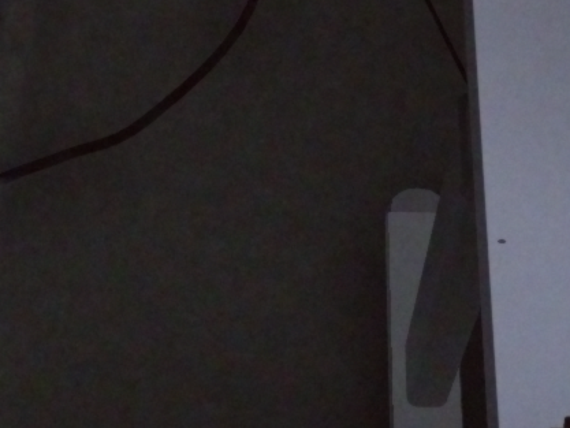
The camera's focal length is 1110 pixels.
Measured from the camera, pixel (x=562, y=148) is 15.2 in away.
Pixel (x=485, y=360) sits 14.4 in from the camera.
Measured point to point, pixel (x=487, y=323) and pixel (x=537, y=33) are 4.5 in apart.
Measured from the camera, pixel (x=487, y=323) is 14.4 in away.
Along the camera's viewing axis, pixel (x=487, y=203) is 14.8 in out.
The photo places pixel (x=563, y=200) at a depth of 14.8 in.
